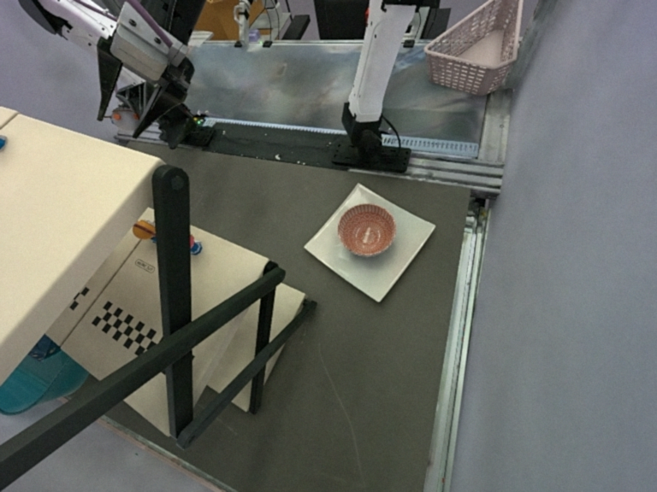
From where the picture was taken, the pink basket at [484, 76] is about 666 mm away.
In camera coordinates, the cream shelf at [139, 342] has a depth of 371 mm.
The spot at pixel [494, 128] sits 680 mm from the camera.
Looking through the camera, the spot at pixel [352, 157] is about 703 mm away.
